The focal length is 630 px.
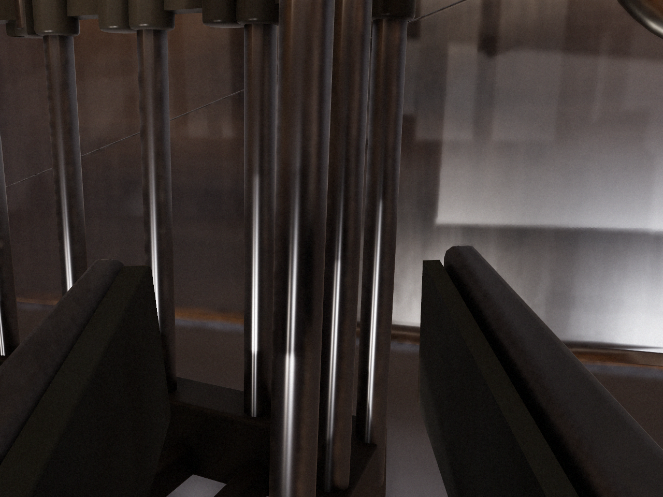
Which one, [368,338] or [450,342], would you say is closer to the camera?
[450,342]

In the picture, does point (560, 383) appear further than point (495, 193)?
No

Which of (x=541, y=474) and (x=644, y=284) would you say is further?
(x=644, y=284)

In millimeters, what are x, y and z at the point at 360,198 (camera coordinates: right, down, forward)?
(5, -9, 109)

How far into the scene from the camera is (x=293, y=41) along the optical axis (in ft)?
0.256

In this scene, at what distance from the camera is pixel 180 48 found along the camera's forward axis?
29.4 centimetres

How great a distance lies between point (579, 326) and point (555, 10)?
120 millimetres

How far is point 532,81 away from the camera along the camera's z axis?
0.238 m

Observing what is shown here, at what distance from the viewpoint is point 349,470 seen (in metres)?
0.127

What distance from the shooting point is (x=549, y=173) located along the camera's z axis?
0.242 metres

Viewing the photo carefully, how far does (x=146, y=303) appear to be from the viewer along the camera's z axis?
7.0 cm

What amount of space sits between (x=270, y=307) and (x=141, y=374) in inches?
3.17

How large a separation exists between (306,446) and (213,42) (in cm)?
23.7

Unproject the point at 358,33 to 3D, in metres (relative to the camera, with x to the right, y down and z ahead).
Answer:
(0.004, -0.035, 0.102)

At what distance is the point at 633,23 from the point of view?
0.728 feet

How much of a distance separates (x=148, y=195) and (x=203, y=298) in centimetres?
16.9

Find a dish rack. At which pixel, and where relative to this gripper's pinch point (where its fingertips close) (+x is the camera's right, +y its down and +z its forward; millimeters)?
[321, 152], offset (4, -24, 4)

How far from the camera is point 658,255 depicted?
23.2 centimetres
